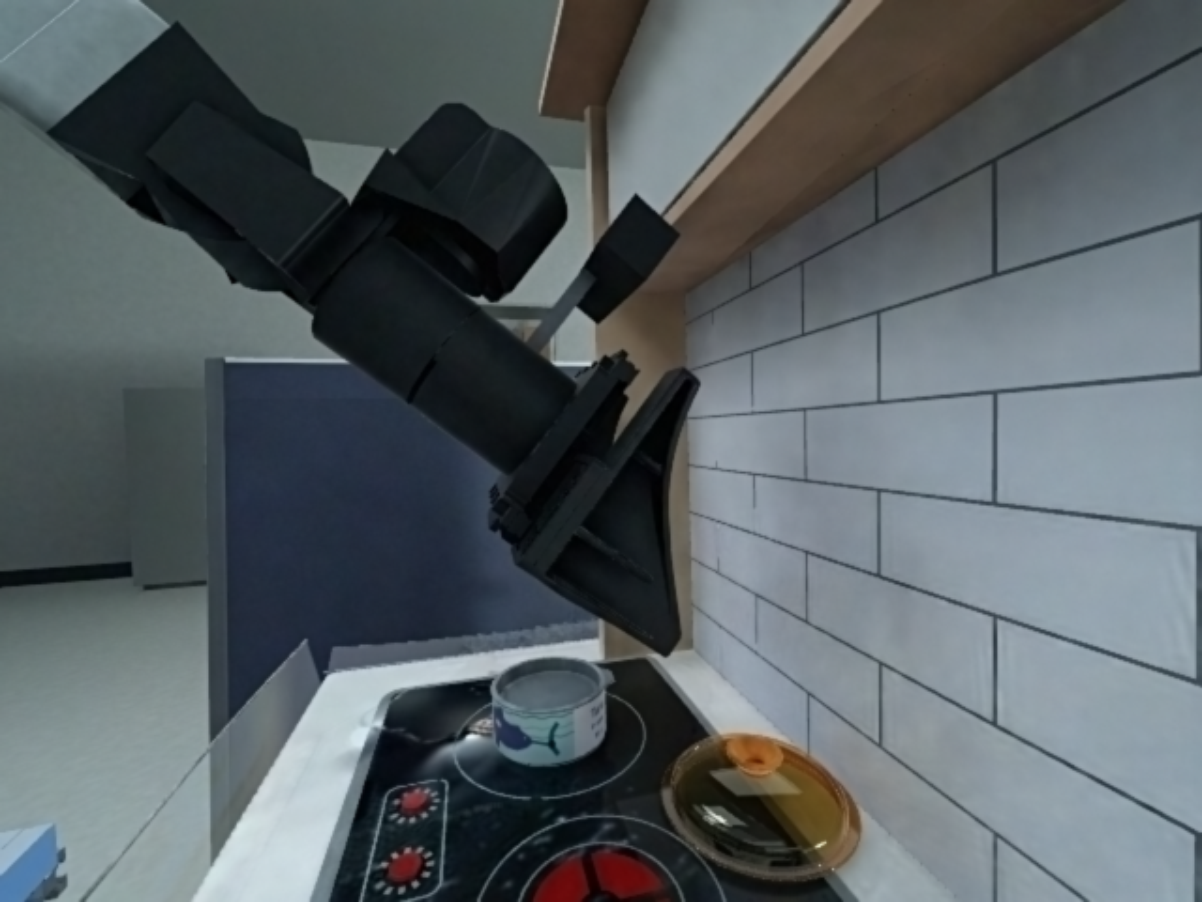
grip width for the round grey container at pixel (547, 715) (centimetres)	6.1
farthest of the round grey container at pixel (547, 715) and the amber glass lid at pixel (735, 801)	round grey container
